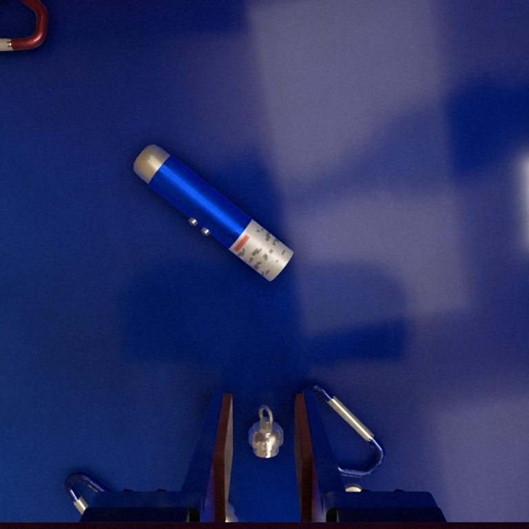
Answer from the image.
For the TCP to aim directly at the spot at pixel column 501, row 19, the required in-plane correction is 8.0 centimetres to the right and 14.0 centimetres up.
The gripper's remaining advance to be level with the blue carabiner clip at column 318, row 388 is 1.0 centimetres.
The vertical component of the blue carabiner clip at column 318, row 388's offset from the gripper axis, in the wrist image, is 0.9 centimetres up.
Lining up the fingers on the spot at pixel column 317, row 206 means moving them 2.0 centimetres to the right and 7.7 centimetres up.
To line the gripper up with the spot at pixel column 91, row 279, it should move 6.4 centimetres to the left and 5.0 centimetres up.
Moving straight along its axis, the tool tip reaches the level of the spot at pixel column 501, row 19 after 1.4 centimetres.
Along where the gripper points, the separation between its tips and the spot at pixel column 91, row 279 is 1.4 centimetres.
